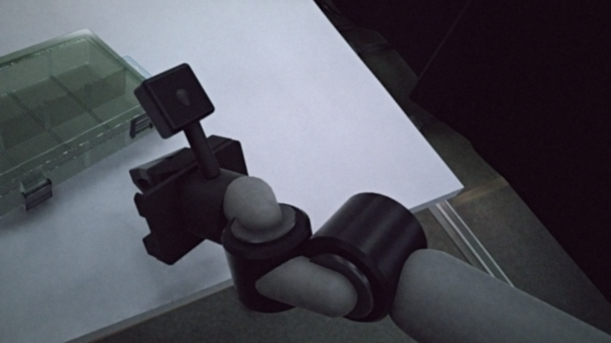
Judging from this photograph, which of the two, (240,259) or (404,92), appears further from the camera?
(404,92)

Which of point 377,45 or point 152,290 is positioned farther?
point 377,45

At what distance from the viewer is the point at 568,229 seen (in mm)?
1616

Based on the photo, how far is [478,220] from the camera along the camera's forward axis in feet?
5.35

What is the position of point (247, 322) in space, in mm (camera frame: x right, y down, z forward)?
(-137, 357, 1163)

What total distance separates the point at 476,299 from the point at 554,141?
141.2 cm

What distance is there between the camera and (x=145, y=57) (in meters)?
0.61

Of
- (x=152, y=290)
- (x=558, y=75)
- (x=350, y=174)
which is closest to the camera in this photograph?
(x=152, y=290)

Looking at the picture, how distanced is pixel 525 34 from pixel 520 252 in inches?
27.12

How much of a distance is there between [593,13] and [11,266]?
1.35 meters

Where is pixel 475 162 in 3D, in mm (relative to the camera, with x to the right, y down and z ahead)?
(626, -32, 1810)

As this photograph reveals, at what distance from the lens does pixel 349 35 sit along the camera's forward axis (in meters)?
2.06

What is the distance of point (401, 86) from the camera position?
1.95 meters

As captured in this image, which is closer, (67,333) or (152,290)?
(67,333)

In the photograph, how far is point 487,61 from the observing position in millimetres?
1523

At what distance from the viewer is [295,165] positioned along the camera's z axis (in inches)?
22.93

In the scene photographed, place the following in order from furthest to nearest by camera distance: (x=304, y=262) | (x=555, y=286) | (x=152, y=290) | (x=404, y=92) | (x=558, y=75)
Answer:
(x=404, y=92), (x=555, y=286), (x=558, y=75), (x=152, y=290), (x=304, y=262)

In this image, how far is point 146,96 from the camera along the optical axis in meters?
0.34

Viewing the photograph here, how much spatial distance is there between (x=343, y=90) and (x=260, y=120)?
0.15 meters

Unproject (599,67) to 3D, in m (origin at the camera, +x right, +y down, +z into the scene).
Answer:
(0.747, -0.265, 1.251)

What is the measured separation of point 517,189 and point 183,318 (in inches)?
49.14

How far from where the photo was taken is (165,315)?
1111mm

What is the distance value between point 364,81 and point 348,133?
0.12m
